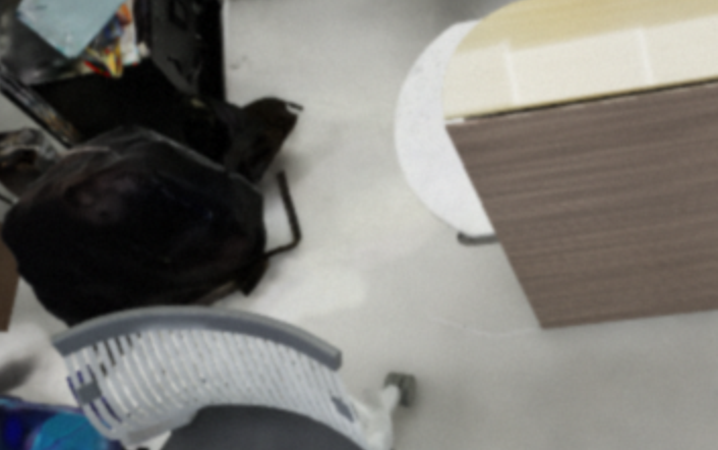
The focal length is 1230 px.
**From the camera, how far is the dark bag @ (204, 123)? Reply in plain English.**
The dark bag @ (204, 123) sits 2.49 m from the camera.

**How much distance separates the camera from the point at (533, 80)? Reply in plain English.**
In this image, the depth of the point at (533, 80) is roughly 1.56 m.

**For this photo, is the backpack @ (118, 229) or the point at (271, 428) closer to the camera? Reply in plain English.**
Between the point at (271, 428) and the backpack @ (118, 229), the nearer to the camera turns out to be the point at (271, 428).

